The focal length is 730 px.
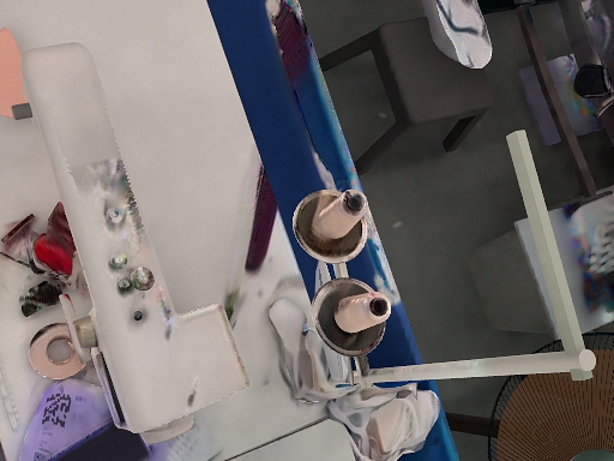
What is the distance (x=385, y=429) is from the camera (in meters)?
1.258

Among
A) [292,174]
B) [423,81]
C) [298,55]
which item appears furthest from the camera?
[423,81]

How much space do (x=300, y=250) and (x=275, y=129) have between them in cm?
26.2

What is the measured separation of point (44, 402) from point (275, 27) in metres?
0.850

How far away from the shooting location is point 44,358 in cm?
106.9

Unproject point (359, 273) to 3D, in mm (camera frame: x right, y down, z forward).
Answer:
(103, 84, 1437)

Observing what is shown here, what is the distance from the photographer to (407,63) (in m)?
1.999

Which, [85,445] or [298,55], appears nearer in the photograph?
[85,445]

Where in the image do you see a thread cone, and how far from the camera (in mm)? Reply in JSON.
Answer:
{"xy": [367, 309], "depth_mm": 968}

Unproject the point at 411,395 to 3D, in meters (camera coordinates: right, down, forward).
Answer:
(0.187, 0.294, 1.296)

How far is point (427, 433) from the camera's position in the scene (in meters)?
1.300

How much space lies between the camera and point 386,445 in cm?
125.3

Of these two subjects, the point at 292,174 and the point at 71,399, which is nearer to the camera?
the point at 71,399

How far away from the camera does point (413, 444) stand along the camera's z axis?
1.299 metres

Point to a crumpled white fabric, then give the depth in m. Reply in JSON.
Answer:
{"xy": [292, 317], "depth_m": 1.234}

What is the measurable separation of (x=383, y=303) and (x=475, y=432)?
1183mm

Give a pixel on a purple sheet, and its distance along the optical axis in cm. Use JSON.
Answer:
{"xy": [71, 417], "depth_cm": 109.3}

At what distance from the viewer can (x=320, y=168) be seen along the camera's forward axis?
146.2 centimetres

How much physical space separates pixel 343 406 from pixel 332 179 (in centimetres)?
44.8

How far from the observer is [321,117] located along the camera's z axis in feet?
4.633
